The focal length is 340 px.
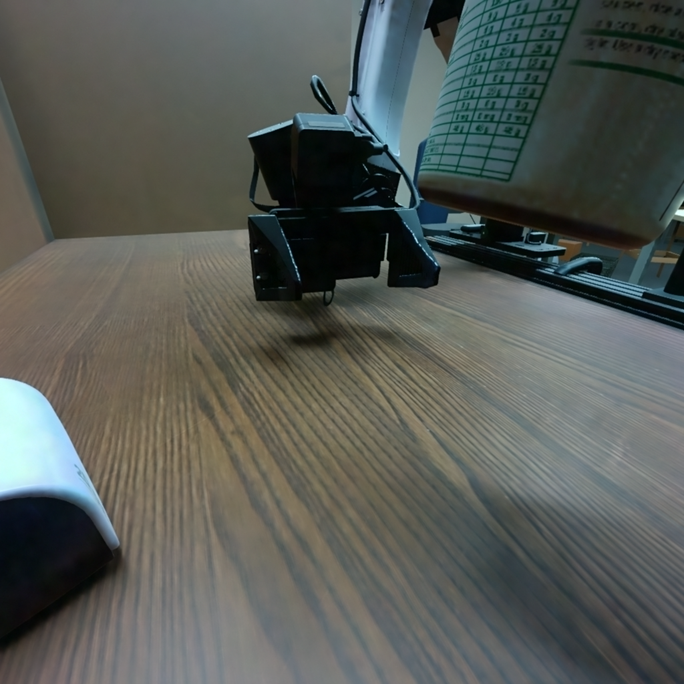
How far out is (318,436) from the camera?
211 mm

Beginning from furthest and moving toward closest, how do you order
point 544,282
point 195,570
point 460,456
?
point 544,282 > point 460,456 > point 195,570

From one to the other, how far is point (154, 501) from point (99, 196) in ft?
2.80

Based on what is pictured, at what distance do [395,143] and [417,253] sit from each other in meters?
0.19

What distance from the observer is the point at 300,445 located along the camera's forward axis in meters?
0.20

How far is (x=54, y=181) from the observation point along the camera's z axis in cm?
71.8

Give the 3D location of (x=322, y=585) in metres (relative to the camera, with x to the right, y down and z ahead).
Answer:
(-0.008, 0.098, 0.135)

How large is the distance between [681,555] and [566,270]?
0.42 m

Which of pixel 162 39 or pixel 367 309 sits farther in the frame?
pixel 162 39

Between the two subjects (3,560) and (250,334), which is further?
(250,334)

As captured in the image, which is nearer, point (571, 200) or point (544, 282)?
point (571, 200)

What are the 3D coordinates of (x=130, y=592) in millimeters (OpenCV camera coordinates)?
(-83, 98, 132)

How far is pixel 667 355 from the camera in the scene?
0.32 m

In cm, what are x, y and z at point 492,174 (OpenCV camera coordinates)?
(3.4, -3.7, 7.5)

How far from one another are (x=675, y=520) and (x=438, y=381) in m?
0.15

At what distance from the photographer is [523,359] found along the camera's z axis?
0.30 metres

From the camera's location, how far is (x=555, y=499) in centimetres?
17.3

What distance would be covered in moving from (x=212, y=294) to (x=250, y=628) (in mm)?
387

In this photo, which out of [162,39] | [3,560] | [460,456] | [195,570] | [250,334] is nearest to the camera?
[3,560]

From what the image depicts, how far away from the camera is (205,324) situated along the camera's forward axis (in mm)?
358

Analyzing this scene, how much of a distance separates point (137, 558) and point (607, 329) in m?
0.45

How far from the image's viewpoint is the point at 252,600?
0.13m

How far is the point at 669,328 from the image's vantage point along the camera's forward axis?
1.217ft
